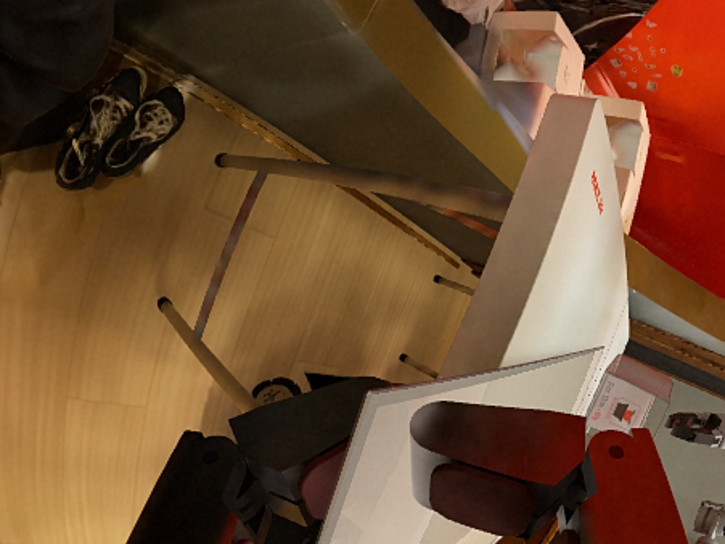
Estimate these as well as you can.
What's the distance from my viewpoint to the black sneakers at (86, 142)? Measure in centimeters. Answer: 49.6 cm
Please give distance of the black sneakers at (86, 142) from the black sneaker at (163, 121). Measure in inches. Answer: 5.5 in
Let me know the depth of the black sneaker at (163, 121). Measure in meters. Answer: 0.579 m
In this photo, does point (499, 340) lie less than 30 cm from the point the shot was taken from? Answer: yes
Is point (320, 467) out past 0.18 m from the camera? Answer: no
